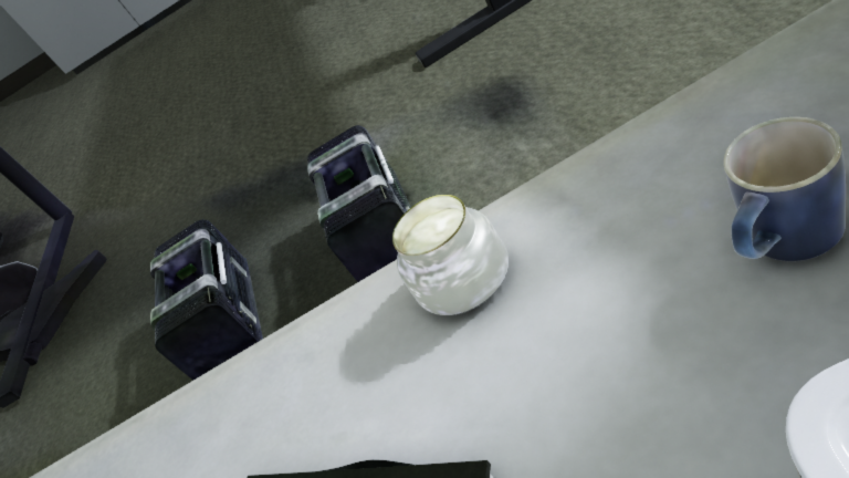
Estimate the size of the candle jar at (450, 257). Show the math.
Physical span ≈ 9.1 cm
Edge pixels: (415, 204), (481, 304)
Apparent span = √((481 - 415)² + (304 - 204)²) = 120 px
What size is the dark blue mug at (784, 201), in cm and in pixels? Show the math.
Physical span ≈ 8.5 cm
Edge pixels: (784, 117), (784, 260)
Apparent span = 260 - 117 = 143 px
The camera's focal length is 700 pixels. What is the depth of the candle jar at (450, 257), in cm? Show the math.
Distance = focal length · physical span / apparent span = 700 · 9.1 / 120 = 53.1 cm
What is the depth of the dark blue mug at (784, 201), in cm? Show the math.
Distance = focal length · physical span / apparent span = 700 · 8.5 / 143 = 41.6 cm
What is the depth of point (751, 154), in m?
0.429
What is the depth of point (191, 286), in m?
1.279
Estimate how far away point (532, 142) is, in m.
1.390
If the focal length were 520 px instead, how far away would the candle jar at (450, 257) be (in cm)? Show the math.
Distance = focal length · physical span / apparent span = 520 · 9.1 / 120 = 39.4 cm
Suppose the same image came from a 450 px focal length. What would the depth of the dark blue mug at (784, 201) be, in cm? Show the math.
Distance = focal length · physical span / apparent span = 450 · 8.5 / 143 = 26.7 cm
